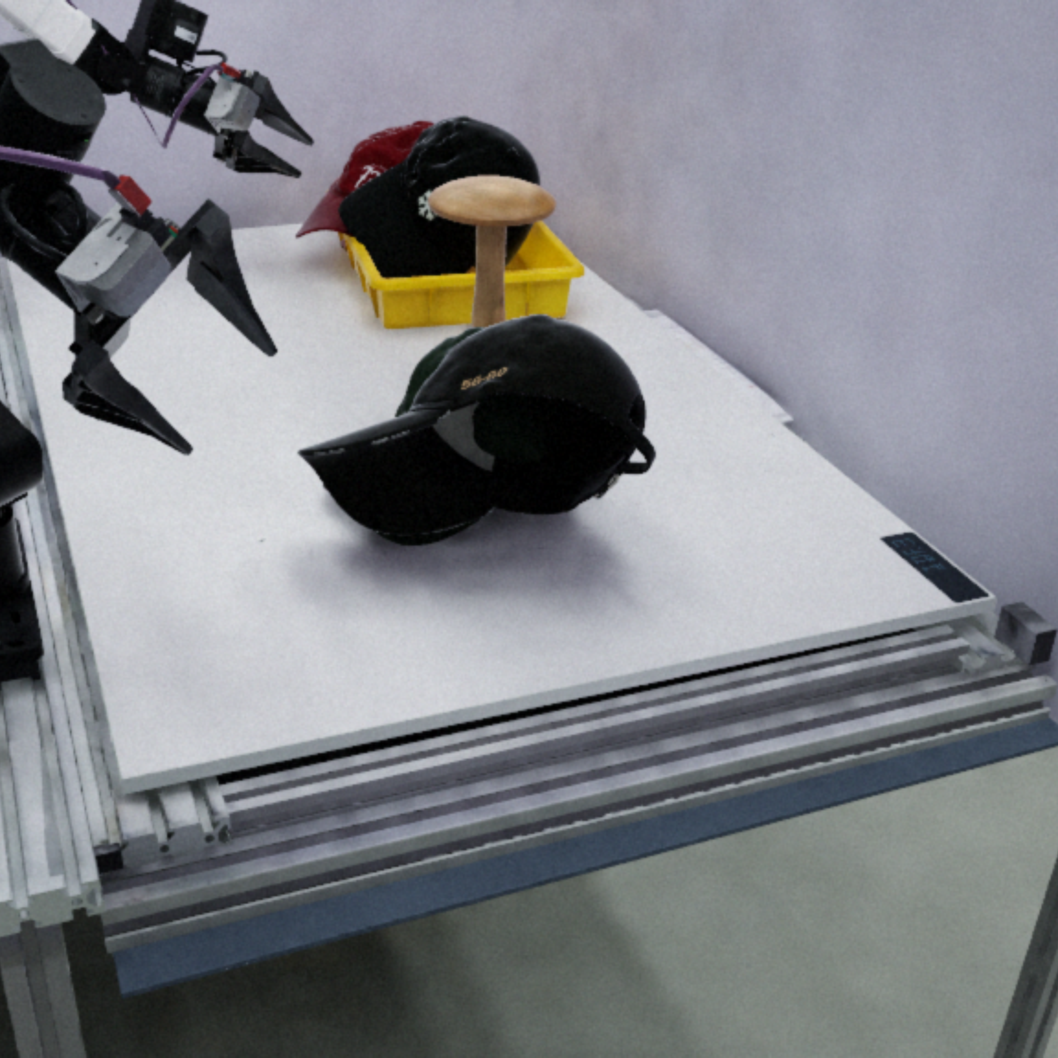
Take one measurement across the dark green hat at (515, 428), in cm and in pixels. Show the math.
Actual size ≈ 6.2 cm
Edge pixels: (474, 428), (547, 428)
Size in the image = 547 - 474 = 73 px
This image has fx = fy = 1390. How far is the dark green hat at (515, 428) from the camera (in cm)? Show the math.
Depth = focal length × actual size / size in the image = 1390 × 6.2 / 73 = 118.1 cm
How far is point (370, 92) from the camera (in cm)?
193.4
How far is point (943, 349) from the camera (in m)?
1.169
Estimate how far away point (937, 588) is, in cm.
114.2
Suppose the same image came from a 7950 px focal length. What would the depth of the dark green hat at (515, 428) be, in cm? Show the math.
Depth = focal length × actual size / size in the image = 7950 × 6.2 / 73 = 675.2 cm
